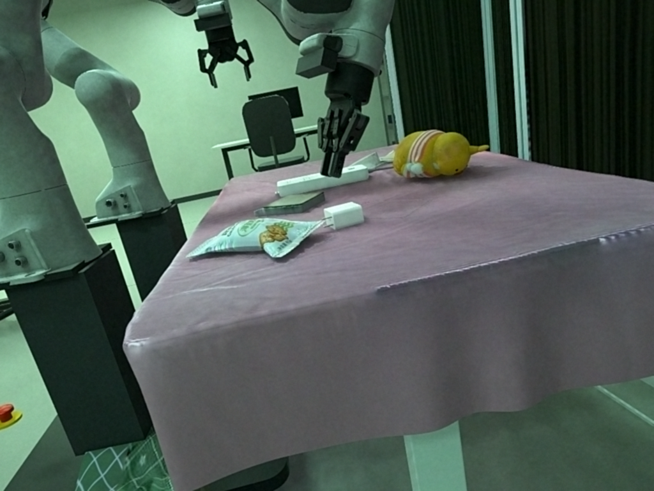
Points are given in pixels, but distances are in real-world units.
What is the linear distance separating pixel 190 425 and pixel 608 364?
461mm

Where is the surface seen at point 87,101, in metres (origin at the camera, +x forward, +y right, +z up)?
(1.116, -0.598, 0.357)

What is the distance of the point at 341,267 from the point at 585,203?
13.49 inches

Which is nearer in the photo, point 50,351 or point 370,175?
point 50,351

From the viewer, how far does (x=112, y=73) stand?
1.175m

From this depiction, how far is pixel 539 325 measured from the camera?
0.484 metres

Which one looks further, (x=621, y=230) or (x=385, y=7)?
(x=385, y=7)

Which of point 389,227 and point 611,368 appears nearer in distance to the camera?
point 611,368

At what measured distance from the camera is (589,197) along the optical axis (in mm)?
619

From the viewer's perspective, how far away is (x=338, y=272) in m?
0.527

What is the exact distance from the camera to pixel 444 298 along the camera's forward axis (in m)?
0.464

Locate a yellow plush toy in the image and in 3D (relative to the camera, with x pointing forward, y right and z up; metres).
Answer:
(430,153), at (0.925, 0.213, 0.191)

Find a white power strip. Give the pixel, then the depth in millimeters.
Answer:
(297,188), 1106 millimeters

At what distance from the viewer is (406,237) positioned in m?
0.605

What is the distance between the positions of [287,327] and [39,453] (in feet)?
3.913

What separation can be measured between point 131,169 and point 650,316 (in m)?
1.196

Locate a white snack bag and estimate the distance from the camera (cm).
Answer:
(288, 234), 66.1 cm

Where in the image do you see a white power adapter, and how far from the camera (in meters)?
(341, 220), 0.710 meters

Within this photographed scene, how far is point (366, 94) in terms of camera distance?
70.7cm

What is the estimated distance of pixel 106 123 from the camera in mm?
1176

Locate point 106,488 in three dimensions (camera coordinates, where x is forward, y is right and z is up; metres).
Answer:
(0.811, -0.399, -0.439)
